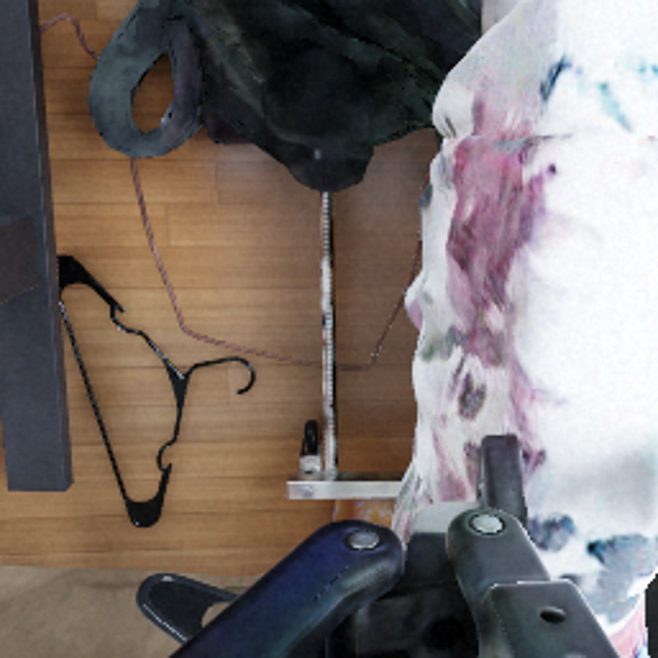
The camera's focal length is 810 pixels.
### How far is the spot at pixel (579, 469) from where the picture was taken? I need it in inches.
Approx. 6.5 inches

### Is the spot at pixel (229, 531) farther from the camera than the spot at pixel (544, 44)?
Yes

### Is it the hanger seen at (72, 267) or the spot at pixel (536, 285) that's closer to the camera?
The spot at pixel (536, 285)

